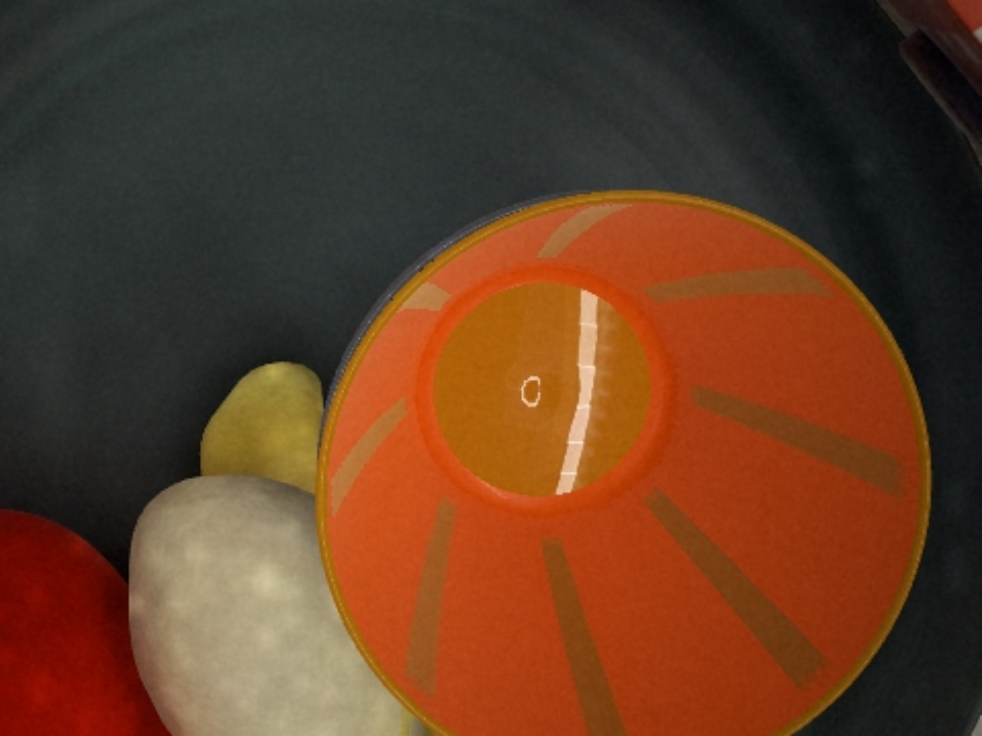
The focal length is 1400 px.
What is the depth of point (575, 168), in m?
0.268
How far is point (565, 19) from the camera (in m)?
0.263
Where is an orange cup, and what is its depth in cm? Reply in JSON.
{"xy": [655, 571], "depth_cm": 23.1}
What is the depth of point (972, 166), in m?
0.235
